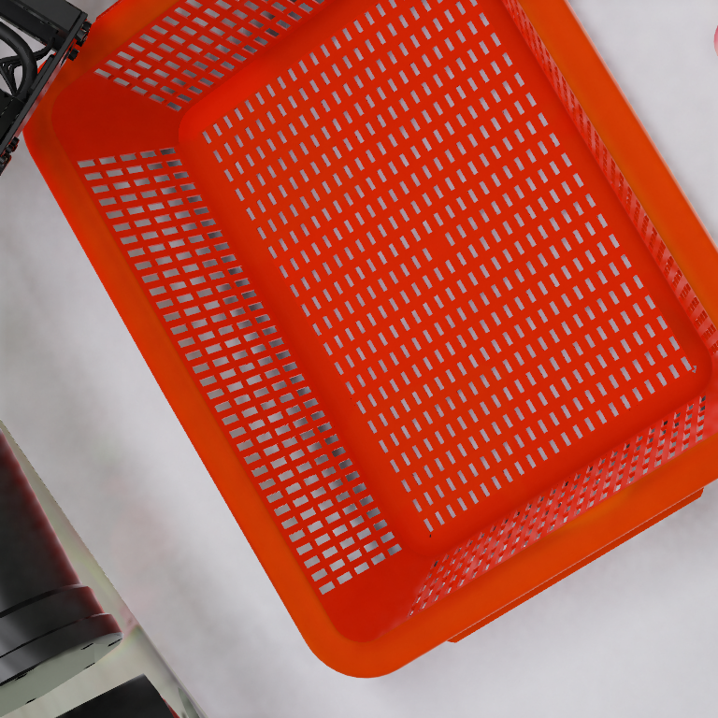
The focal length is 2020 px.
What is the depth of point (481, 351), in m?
1.007
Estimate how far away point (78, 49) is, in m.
0.950
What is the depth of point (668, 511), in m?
0.893
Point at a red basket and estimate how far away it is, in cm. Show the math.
Location: (555, 68)
Endpoints: (162, 392), (640, 119)
Size in pixels = sqrt((640 - 162)**2 + (392 - 119)**2) = 550 px
True size ~ 25.7 cm
Distance from the camera = focal length * true size / size in pixels = 2020 * 25.7 / 550 = 94.4 cm
